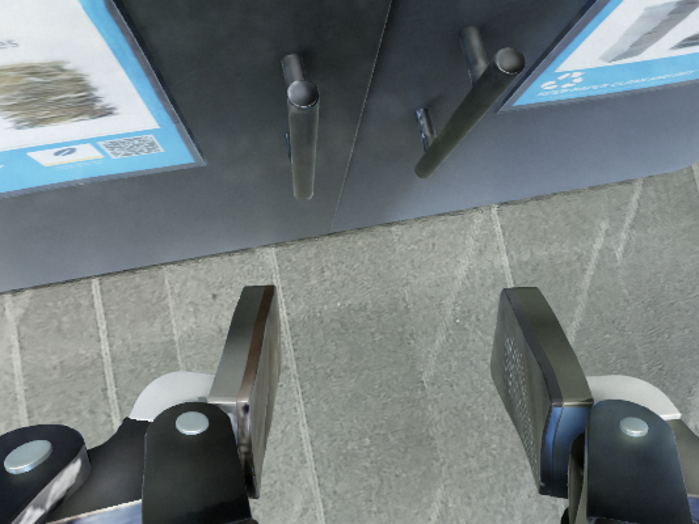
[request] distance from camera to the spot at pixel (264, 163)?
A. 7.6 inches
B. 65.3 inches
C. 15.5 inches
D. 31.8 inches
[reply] C
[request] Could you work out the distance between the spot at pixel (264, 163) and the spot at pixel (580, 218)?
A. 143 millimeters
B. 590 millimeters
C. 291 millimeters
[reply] B
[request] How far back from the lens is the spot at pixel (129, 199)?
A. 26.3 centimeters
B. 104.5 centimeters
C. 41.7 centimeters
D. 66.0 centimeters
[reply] C
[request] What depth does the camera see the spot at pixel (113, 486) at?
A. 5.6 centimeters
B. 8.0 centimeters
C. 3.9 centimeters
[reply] B
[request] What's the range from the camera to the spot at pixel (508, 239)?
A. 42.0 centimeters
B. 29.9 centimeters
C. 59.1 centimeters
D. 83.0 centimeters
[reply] D
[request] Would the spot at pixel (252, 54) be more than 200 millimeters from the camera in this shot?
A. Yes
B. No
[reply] A
